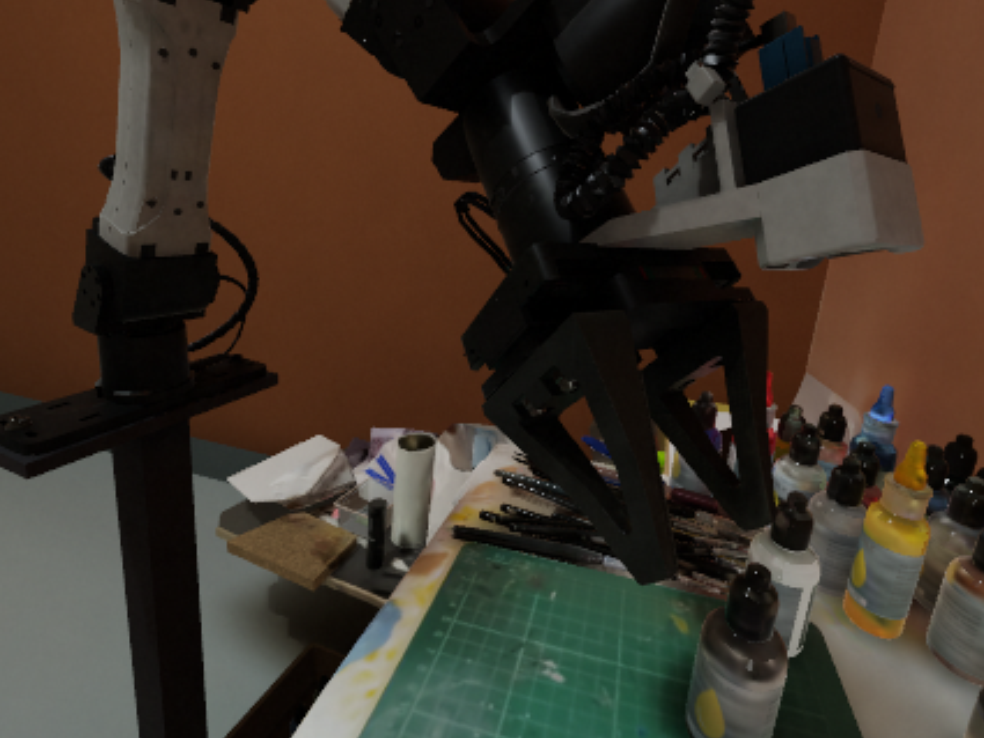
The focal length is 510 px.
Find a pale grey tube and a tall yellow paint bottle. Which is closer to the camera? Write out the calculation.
Pale grey tube: at (415, 482), depth ≈ 95.6 cm
Tall yellow paint bottle: at (874, 584), depth ≈ 29.1 cm
Compare the depths: 29.1 < 95.6
Closer: tall yellow paint bottle
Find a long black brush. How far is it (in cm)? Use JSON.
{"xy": [563, 549], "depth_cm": 33.1}
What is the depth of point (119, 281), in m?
0.387
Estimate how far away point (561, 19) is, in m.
0.206
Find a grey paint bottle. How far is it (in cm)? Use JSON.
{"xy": [723, 681], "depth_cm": 20.8}
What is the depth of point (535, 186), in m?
0.199
